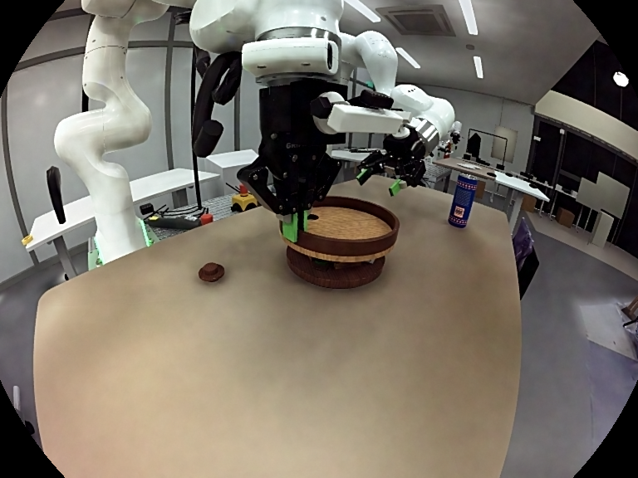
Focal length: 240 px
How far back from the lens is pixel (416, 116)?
Around 502 mm.

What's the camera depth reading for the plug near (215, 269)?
Around 310 mm.

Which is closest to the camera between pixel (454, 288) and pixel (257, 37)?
Pixel (257, 37) is nearer the lens.

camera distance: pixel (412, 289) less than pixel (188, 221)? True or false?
True

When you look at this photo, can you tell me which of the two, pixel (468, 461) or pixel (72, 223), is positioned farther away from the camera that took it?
Pixel (72, 223), by depth.

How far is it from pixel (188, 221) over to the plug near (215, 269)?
Around 492 mm.

